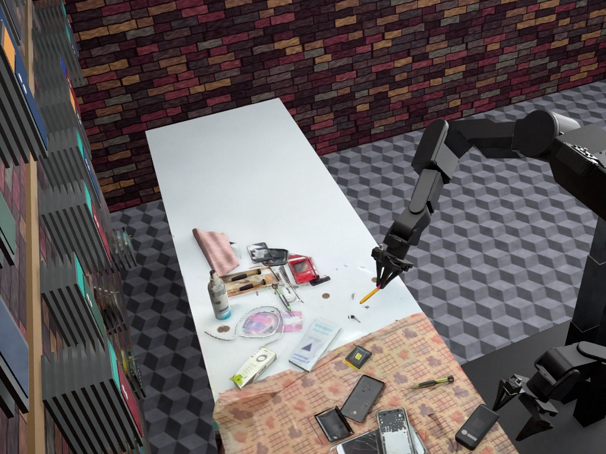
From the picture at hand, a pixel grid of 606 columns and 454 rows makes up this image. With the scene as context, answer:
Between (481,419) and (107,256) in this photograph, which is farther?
(107,256)

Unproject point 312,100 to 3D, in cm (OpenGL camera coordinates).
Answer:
(5.2, 68.1, -356.1)

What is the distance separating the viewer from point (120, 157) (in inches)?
133.81

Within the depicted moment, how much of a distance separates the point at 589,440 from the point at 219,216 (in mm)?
1366

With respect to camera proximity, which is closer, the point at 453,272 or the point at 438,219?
the point at 453,272

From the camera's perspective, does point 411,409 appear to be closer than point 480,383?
Yes

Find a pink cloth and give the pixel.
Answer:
(210, 246)

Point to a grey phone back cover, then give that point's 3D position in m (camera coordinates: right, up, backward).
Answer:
(360,402), at (0.142, -0.434, -1.635)

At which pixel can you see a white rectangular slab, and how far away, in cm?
[316,340], 178.9 cm

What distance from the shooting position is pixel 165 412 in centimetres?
255.8

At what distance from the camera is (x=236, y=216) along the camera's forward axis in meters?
2.253

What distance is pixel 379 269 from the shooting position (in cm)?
184.0

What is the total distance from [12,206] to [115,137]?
2.016 m

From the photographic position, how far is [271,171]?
2439mm

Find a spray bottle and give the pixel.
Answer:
(223, 307)

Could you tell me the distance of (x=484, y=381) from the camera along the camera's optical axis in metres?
2.227

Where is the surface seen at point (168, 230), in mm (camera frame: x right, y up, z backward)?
(-689, -20, -3414)

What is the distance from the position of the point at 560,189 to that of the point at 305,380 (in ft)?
7.178

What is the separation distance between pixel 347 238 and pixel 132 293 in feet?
4.513

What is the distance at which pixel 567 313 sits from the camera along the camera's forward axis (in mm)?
2744

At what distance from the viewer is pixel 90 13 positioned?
2.935 m
